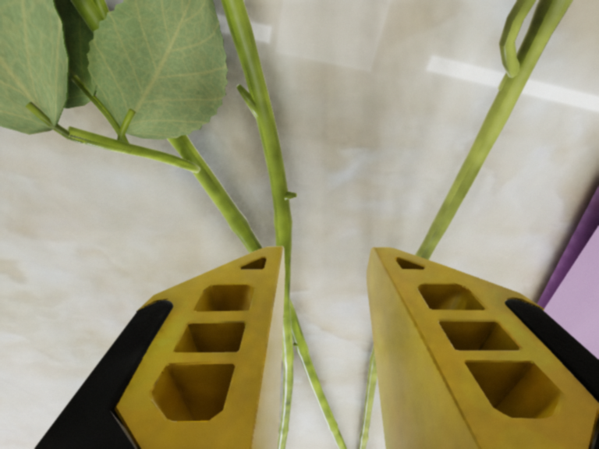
farther object (the surface at (x=256, y=264) | the surface at (x=427, y=188))	the surface at (x=427, y=188)
the surface at (x=176, y=363) vs the surface at (x=341, y=343) nearer	the surface at (x=176, y=363)
farther of the surface at (x=83, y=185) and the surface at (x=136, y=101)	the surface at (x=83, y=185)
distance camera to the surface at (x=331, y=222)	13.8 centimeters
